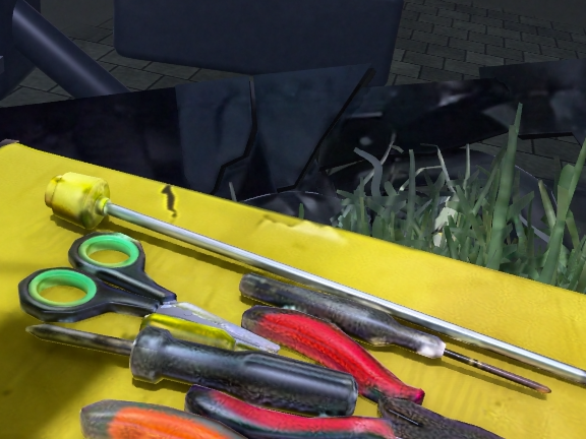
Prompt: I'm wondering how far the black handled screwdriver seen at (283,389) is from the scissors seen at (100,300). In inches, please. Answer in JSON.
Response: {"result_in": 4.0}

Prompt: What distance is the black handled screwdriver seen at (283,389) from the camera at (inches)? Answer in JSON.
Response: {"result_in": 11.2}

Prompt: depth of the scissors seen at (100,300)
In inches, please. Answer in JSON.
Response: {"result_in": 13.1}

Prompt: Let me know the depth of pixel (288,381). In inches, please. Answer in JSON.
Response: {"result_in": 11.3}

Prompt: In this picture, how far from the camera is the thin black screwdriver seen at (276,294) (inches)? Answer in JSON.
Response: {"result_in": 13.6}

